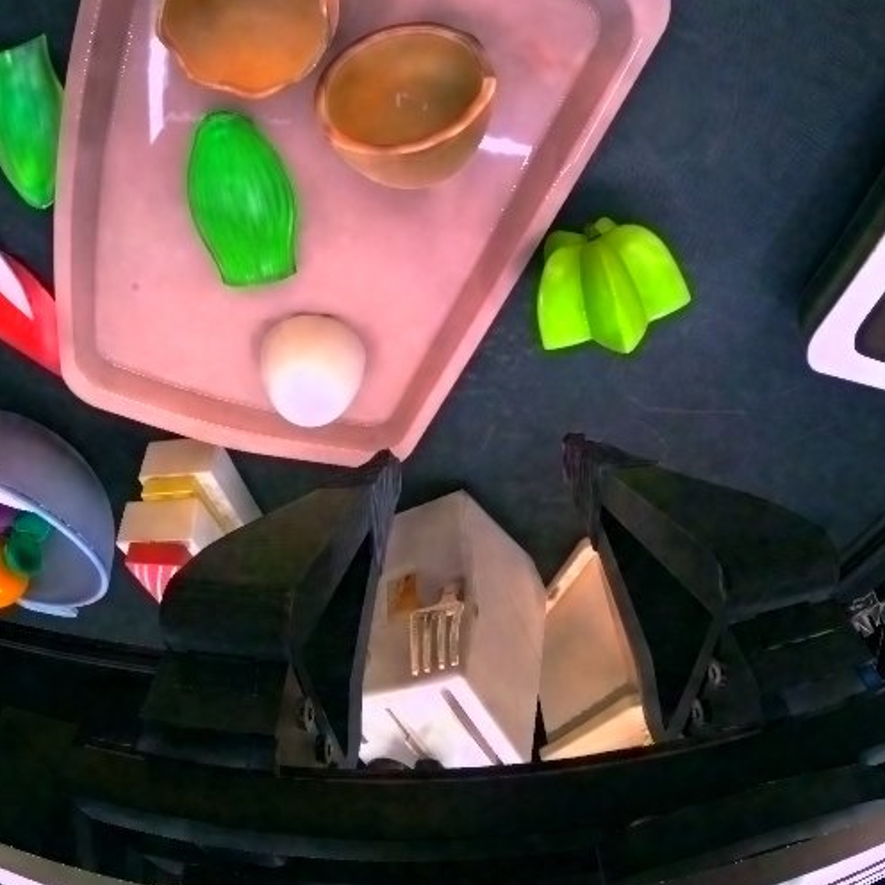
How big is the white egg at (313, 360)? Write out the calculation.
True span ~ 3.8 cm
Opposite edges: (313, 316), (313, 426)
Span in pixels = 426 - 316 = 110 px
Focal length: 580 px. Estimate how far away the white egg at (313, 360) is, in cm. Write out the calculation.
Depth = focal length * true span / span in pixels = 580 * 3.8 / 110 = 20.0 cm
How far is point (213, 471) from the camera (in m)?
0.222
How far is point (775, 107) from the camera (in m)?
0.164
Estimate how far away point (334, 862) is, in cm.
6.1
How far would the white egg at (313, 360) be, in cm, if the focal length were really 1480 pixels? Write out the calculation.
Depth = focal length * true span / span in pixels = 1480 * 3.8 / 110 = 51.1 cm
